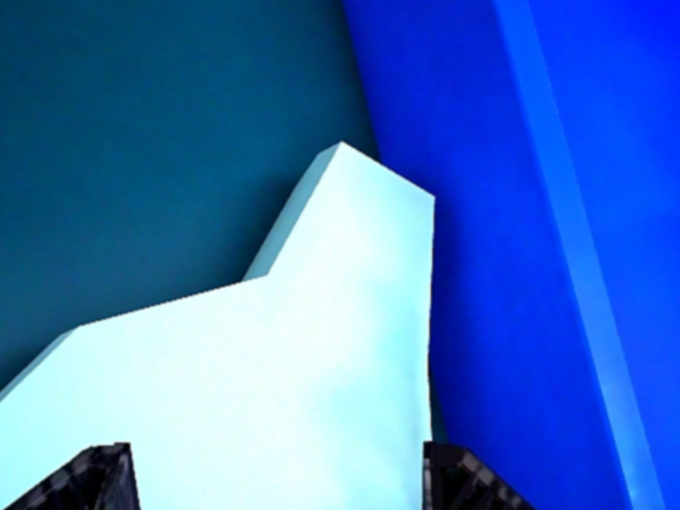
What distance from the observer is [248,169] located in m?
0.29

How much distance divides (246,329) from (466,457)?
121mm

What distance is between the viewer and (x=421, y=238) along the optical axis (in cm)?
26.2

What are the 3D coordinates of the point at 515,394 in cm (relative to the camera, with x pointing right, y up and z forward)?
(4.4, -3.5, 26.1)

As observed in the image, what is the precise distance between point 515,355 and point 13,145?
13.4 centimetres

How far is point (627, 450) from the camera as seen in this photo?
234 mm

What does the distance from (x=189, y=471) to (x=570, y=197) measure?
4.25 inches

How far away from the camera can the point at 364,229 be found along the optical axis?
0.831ft

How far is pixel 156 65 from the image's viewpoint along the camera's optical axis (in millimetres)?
283

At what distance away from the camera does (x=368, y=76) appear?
0.998ft

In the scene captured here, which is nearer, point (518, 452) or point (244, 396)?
point (244, 396)

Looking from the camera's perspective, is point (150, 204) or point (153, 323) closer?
point (153, 323)

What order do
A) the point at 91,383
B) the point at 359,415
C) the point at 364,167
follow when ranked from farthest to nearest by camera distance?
the point at 364,167 → the point at 359,415 → the point at 91,383

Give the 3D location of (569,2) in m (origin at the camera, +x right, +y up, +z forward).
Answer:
(0.059, 0.065, 0.270)

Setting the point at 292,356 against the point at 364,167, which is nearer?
the point at 292,356

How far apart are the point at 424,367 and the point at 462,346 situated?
1.06 inches

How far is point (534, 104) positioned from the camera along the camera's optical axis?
0.25 meters

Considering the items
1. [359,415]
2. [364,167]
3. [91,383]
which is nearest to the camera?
[91,383]

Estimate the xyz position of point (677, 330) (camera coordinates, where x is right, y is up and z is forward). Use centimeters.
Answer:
(8.4, -1.9, 25.6)

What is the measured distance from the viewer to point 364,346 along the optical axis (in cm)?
24.4

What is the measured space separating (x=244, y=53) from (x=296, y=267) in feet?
0.26

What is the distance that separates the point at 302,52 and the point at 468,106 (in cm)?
6.0

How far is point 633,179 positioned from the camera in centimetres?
26.3
